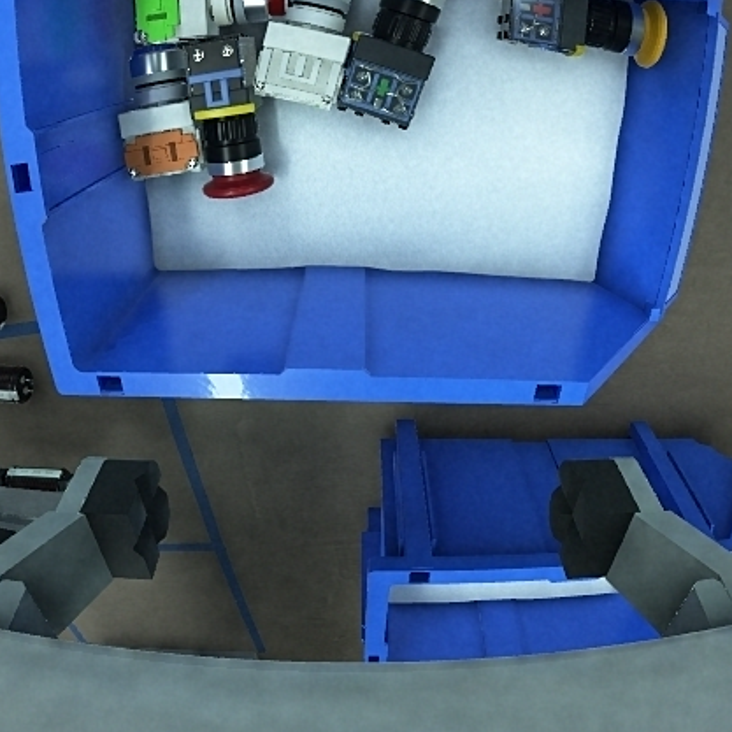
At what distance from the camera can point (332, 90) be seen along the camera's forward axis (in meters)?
0.24

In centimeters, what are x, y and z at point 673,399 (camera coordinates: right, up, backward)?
(24.5, -2.4, -41.2)

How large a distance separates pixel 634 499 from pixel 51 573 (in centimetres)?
10.2

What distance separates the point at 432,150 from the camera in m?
0.29

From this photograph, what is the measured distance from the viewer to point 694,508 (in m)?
0.34

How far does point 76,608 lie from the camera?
8.8 cm

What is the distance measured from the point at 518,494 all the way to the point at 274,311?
0.20 meters

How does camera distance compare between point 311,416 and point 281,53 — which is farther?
point 311,416

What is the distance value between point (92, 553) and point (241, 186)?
0.21 meters

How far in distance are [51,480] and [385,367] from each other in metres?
0.31

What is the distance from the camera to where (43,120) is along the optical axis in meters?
0.18

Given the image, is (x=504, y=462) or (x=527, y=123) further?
(x=504, y=462)

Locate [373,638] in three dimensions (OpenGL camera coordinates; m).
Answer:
(0.005, -0.172, -0.334)

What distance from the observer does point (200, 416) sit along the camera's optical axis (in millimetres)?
417

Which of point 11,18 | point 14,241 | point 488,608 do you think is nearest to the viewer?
point 11,18

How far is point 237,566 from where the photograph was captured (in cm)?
50.9

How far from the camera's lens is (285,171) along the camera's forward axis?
29.2cm
